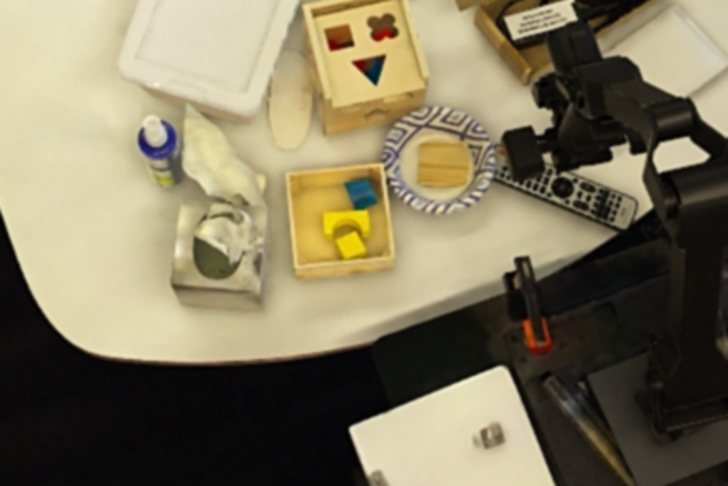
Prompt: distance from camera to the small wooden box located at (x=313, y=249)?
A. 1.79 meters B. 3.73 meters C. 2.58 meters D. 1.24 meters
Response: A.

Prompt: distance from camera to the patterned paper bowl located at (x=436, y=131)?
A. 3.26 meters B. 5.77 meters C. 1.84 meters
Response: C.

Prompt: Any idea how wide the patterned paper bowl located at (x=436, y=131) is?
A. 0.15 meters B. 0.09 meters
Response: A.

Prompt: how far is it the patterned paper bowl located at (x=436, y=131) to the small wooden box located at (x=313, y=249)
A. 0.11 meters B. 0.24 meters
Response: B.

